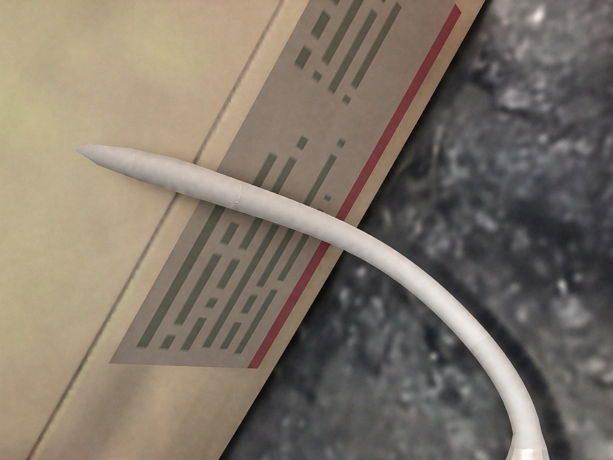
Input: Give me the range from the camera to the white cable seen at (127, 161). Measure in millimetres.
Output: 179 mm from the camera.
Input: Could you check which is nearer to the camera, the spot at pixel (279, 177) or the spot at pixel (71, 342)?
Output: It looks like the spot at pixel (71, 342) is nearer.
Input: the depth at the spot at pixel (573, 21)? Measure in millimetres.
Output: 279 mm.
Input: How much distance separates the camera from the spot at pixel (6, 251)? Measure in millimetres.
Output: The depth is 167 mm.
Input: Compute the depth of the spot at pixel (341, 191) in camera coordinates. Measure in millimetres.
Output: Around 267 mm.
